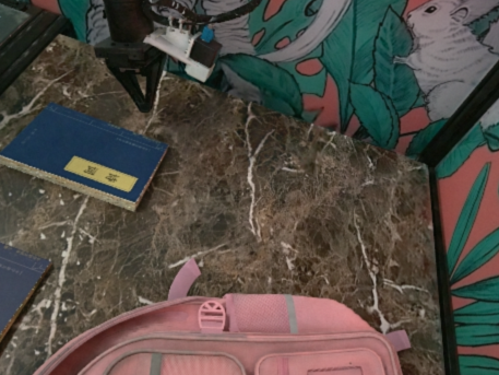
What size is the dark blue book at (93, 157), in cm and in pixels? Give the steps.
Physical size ~ 18.9 cm
Opposite edges: (20, 131), (151, 178)
Apparent size = sqrt((151 - 20)**2 + (178 - 131)**2) = 139 px
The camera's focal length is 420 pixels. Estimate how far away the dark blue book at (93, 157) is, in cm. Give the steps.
Distance = focal length * physical size / apparent size = 420 * 18.9 / 139 = 57.1 cm
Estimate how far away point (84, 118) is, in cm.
62.9
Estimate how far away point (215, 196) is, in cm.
61.9
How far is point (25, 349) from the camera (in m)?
0.441
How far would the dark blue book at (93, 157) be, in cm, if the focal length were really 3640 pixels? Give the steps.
Distance = focal length * physical size / apparent size = 3640 * 18.9 / 139 = 494.9 cm
